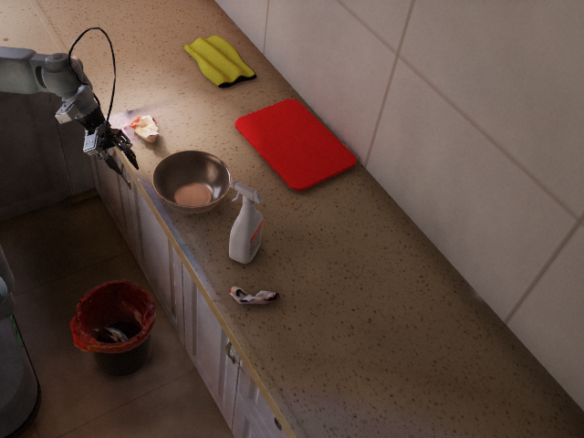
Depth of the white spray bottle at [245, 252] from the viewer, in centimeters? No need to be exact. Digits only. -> 156
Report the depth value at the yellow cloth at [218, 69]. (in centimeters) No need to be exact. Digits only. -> 207
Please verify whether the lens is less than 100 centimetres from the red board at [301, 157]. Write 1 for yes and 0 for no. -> 0
